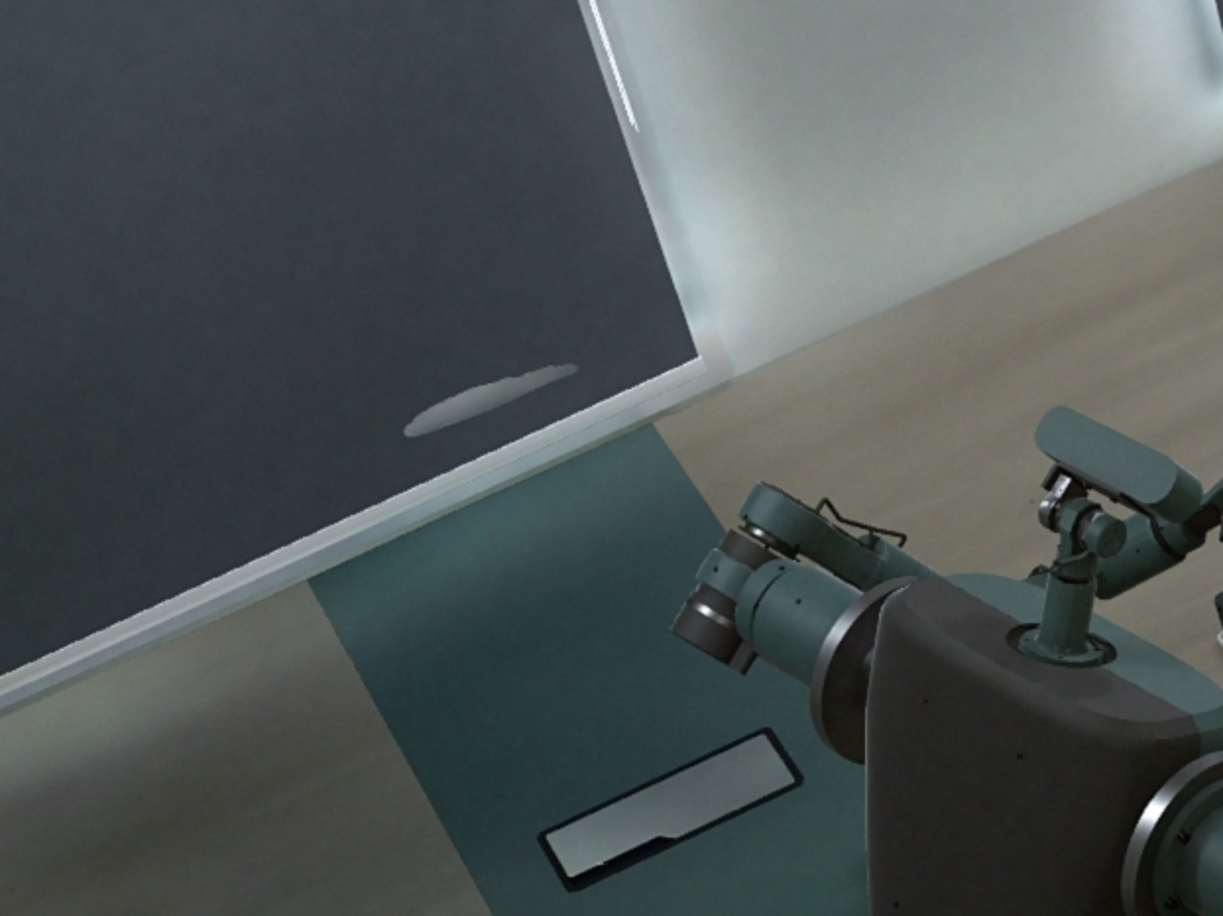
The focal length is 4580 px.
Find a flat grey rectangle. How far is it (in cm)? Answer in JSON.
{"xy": [681, 812], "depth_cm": 443.5}
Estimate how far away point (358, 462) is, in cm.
480.7
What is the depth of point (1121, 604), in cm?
453.9
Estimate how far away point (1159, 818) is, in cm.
356.3
